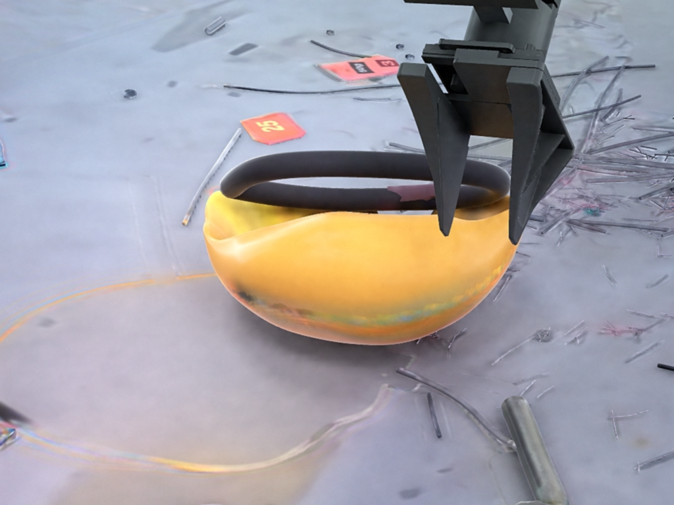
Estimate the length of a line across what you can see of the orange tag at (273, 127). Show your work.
Physical span ≈ 5.7 cm
Edge pixels: (248, 134), (298, 121)
Apparent span = √((298 - 248)² + (134 - 121)²) = 52 px
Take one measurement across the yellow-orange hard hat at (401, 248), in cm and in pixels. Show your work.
Physical span ≈ 24.0 cm
Edge pixels: (205, 241), (515, 253)
Apparent span = √((515 - 205)² + (253 - 241)²) = 310 px
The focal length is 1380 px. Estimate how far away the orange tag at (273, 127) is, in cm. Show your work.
Distance = focal length × physical span / apparent span = 1380 × 5.7 / 52 = 151.3 cm
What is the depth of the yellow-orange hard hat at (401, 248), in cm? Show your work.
Distance = focal length × physical span / apparent span = 1380 × 24.0 / 310 = 106.8 cm
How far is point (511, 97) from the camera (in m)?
0.87
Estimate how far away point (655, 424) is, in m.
0.98
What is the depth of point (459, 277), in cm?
100.5
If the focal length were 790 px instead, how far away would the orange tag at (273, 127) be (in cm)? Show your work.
Distance = focal length × physical span / apparent span = 790 × 5.7 / 52 = 86.6 cm
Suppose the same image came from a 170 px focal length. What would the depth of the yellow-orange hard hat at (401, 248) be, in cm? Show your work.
Distance = focal length × physical span / apparent span = 170 × 24.0 / 310 = 13.2 cm
